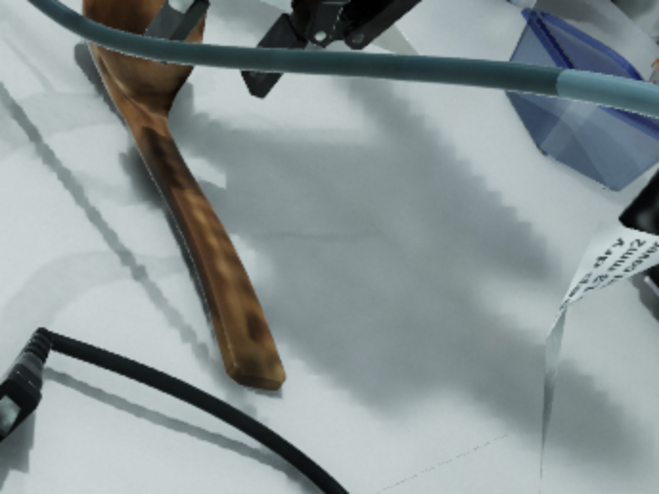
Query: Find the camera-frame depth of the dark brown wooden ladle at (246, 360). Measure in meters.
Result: Approximately 0.548 m.
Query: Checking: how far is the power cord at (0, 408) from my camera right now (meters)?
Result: Approximately 0.416 m.
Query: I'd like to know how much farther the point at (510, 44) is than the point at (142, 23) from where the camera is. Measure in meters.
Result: Approximately 0.551 m.
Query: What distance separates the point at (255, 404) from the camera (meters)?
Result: Approximately 0.544 m.
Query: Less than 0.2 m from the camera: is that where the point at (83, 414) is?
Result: No.
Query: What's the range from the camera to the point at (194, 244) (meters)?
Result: Approximately 0.589 m.
